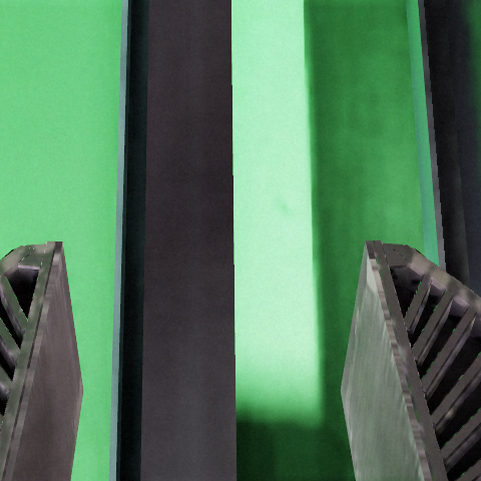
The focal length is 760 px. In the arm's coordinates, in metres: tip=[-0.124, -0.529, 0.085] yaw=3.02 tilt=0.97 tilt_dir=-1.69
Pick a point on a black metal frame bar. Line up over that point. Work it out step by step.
Black metal frame bar: pixel (194, 304)
Spot straight below the gripper: (211, 332)
Gap right in the image ≈ -0.002 m
Gap up in the image ≈ 0.004 m
Image right, in the arm's axes = (cos(yaw), sin(yaw)) = (cos(3.02), sin(3.02)) = (-0.993, 0.121)
Image up, in the arm's axes = (-sin(yaw), cos(yaw)) = (-0.121, -0.993)
Move = gap right × image right + gap up × image up = -0.002 × (-0.993, 0.121) + 0.004 × (-0.121, -0.993) = (0.002, -0.004) m
Target = tip + move = (-0.124, -0.529) + (0.002, -0.004) = (-0.122, -0.533) m
Length of the move = √(0.002² + (-0.004)²) = 0.004 m
Lined up already (within 0.02 m)? 0.004 < 0.02, so yes
